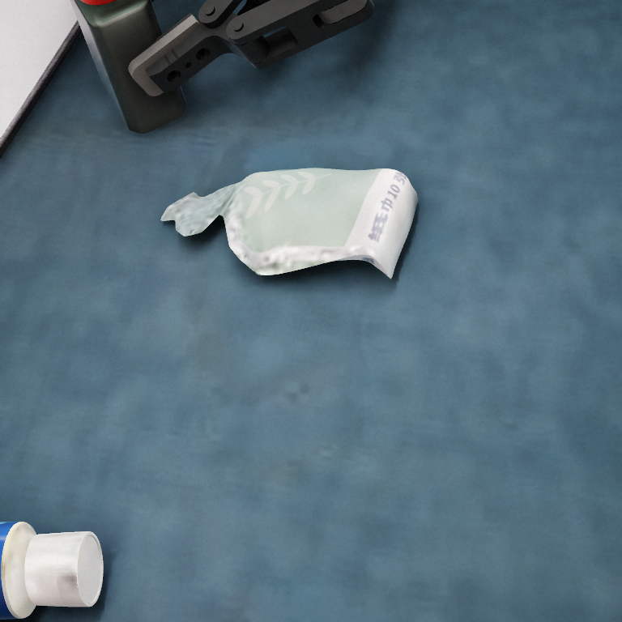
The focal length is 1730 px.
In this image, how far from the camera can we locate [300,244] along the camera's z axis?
71.4 cm

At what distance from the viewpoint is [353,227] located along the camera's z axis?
707 millimetres

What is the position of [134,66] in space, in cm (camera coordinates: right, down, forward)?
(-7.7, -10.7, 75.0)

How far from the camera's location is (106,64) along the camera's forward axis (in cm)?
75.3

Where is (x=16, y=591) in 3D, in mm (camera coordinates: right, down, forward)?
(-108, 103, 632)

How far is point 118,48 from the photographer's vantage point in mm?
745

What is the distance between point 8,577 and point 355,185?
216 mm

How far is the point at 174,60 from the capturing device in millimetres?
747

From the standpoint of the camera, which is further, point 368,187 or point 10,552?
point 368,187

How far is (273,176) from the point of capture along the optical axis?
2.392 ft

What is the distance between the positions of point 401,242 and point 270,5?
0.12 metres

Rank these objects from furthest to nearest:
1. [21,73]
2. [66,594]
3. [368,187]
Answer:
[21,73] > [368,187] > [66,594]

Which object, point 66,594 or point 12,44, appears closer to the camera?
point 66,594

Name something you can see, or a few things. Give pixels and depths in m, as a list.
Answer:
- green small packet (284, 232): 0.719 m

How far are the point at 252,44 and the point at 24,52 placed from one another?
0.471 ft

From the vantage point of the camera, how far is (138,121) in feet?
2.56

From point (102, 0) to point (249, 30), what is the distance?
0.07m

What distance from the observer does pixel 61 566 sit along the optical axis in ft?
2.06
